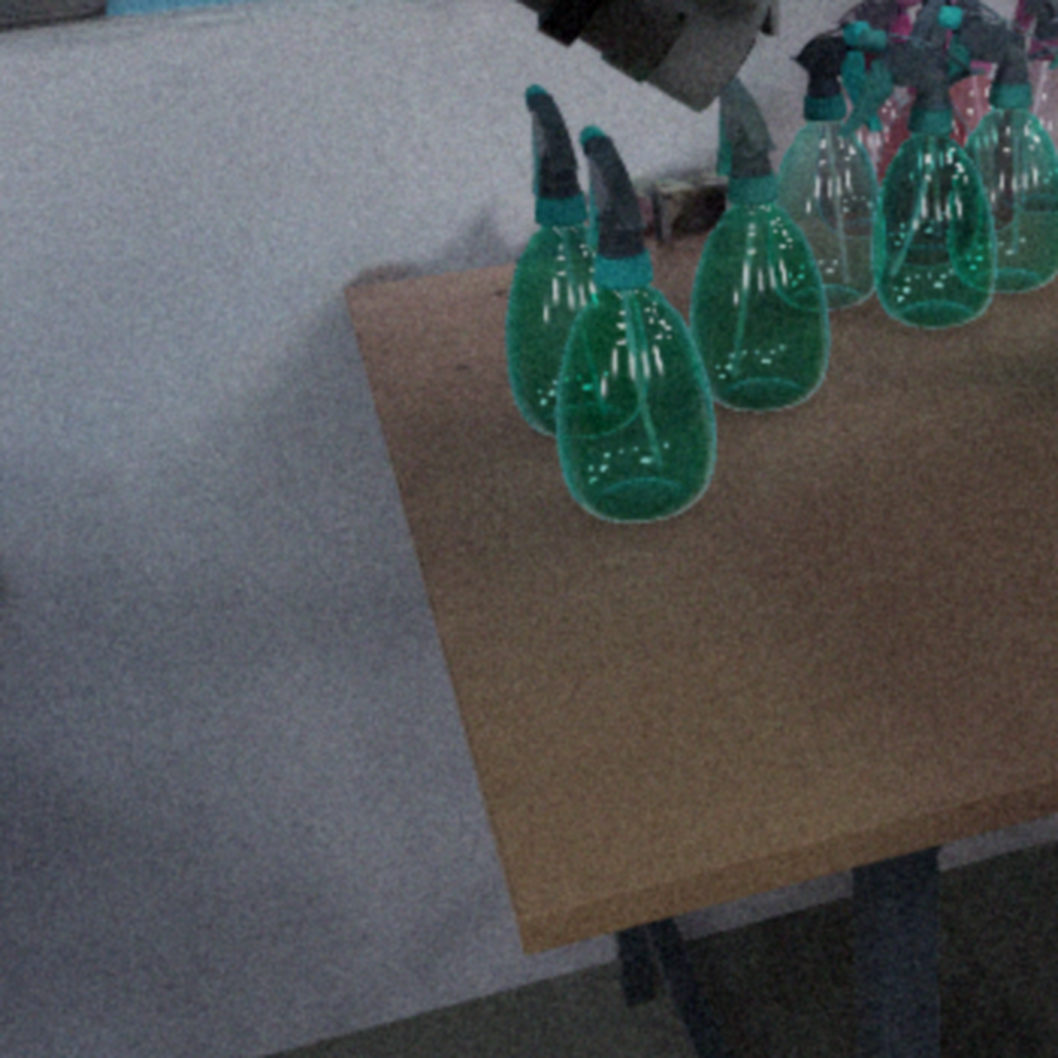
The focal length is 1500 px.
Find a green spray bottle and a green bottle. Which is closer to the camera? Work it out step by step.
Green spray bottle: at (621, 442), depth ≈ 77.0 cm
Green bottle: at (956, 279), depth ≈ 101.4 cm
Comparison: 77.0 < 101.4
Closer to the camera: green spray bottle
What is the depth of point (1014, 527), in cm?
77.4
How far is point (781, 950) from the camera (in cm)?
156.0
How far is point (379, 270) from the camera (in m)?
1.22
